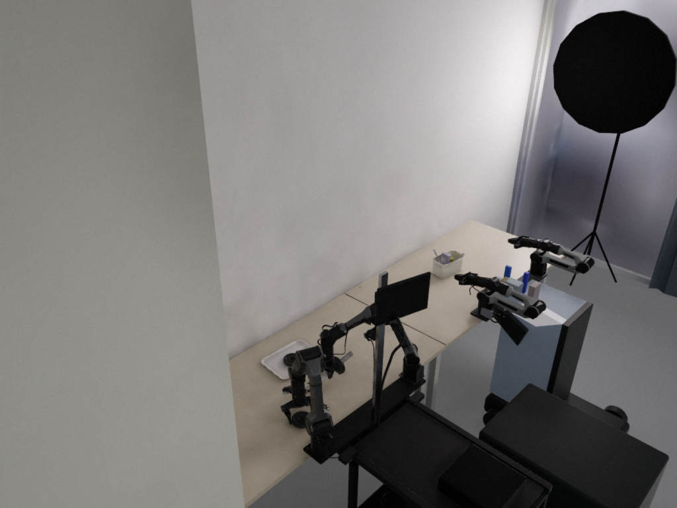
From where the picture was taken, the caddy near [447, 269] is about 3.58 m away.
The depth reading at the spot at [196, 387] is 1.50 m.
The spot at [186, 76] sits 1.18 m from the camera.
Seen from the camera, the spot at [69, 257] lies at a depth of 1.13 m.
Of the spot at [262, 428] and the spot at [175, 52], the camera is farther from the spot at [262, 428].
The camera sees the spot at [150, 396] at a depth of 1.40 m.
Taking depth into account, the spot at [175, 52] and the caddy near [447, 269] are 2.67 m apart.
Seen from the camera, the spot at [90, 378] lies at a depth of 1.26 m.
